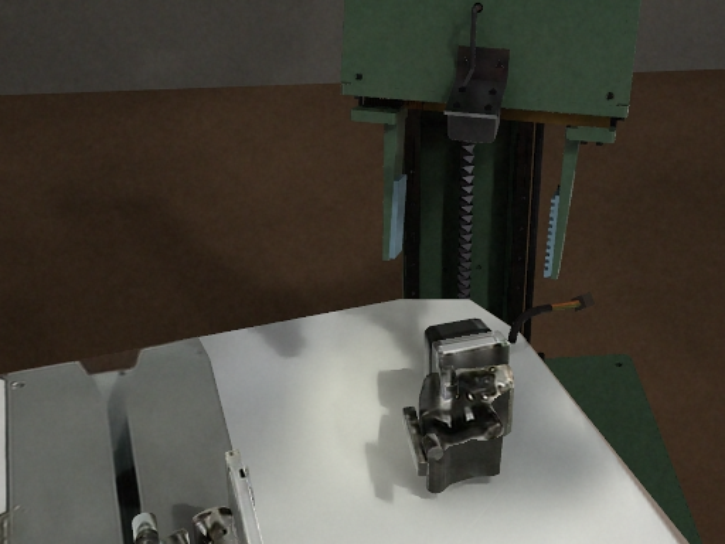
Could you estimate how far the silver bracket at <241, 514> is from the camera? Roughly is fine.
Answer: 22 in
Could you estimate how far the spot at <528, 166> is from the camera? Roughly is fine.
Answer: 47 in
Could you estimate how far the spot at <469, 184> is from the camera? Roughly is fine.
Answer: 47 in
